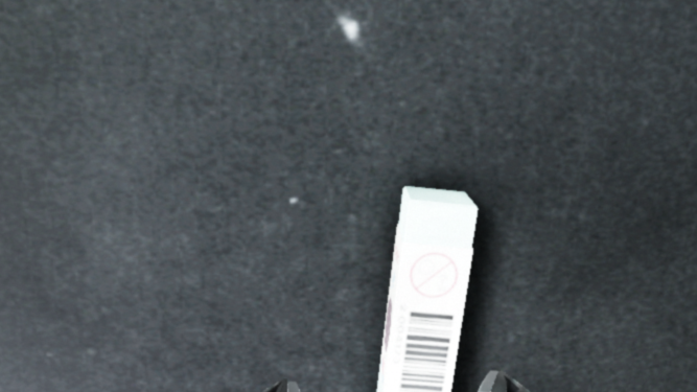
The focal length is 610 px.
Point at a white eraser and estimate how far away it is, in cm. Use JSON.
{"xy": [435, 283], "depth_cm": 12.8}
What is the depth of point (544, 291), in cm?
14.6
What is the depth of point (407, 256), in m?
0.127
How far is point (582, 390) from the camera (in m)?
0.154
